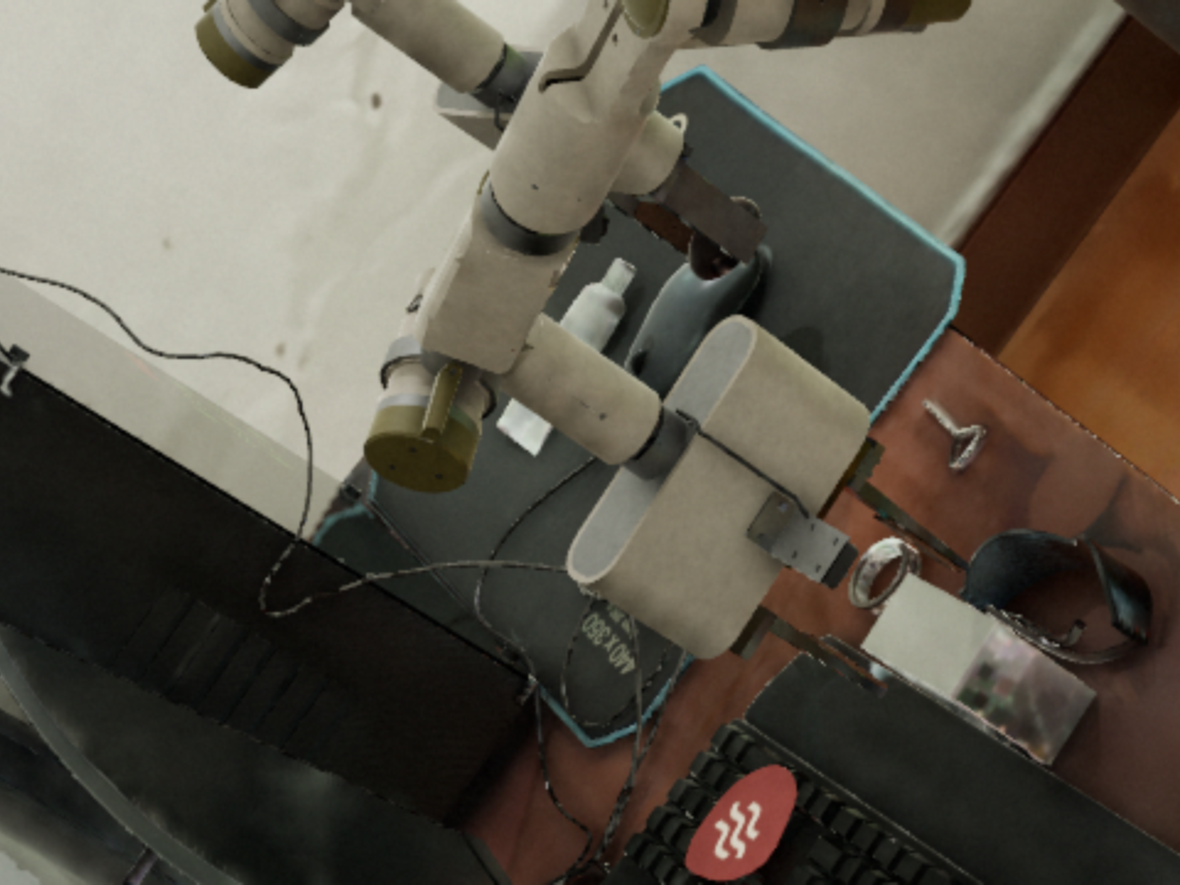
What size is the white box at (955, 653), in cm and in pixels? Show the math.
True size: about 12.0 cm
Edges: (885, 608), (1073, 729)
Size in pixels = sqrt((1073 - 885)^2 + (729 - 608)^2) = 224 px
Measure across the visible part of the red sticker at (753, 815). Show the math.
True size: about 7.2 cm
Edges: (707, 877), (788, 769)
Size in pixels = sqrt((788 - 707)^2 + (877 - 769)^2) = 135 px
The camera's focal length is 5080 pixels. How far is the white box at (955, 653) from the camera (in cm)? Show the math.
Depth = focal length * true size / size in pixels = 5080 * 12.0 / 224 = 272.1 cm
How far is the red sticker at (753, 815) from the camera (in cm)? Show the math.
Depth = focal length * true size / size in pixels = 5080 * 7.2 / 135 = 270.9 cm
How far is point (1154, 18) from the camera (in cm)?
278.9
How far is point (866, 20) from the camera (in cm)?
210.0
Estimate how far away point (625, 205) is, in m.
2.984
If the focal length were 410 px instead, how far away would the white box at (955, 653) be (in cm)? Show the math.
Depth = focal length * true size / size in pixels = 410 * 12.0 / 224 = 22.0 cm
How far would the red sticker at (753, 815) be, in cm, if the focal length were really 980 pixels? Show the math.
Depth = focal length * true size / size in pixels = 980 * 7.2 / 135 = 52.3 cm
